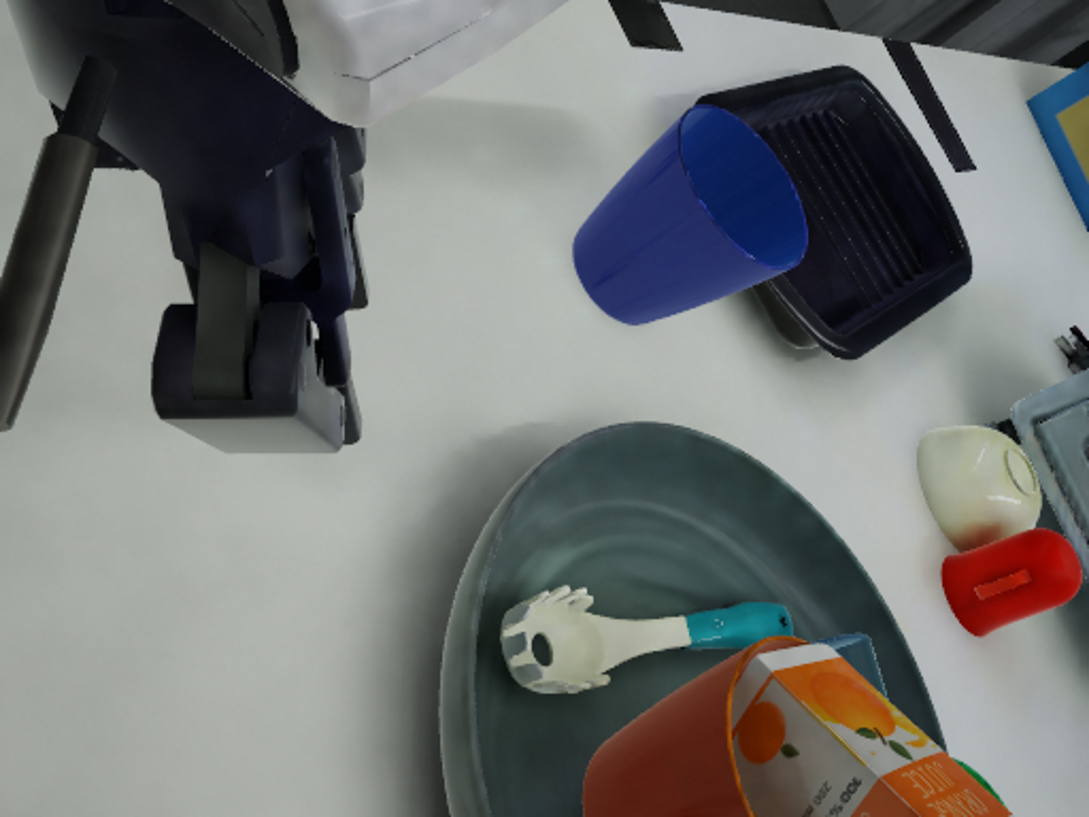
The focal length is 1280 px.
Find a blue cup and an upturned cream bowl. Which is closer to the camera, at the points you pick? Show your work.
Blue cup: at (741, 203), depth ~ 56.5 cm
Upturned cream bowl: at (970, 477), depth ~ 67.2 cm
Depths: 56.5 < 67.2
Closer: blue cup
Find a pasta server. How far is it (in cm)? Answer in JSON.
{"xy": [573, 652], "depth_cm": 44.8}
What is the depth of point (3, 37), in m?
0.405
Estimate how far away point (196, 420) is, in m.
0.239
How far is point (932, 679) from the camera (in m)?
0.613
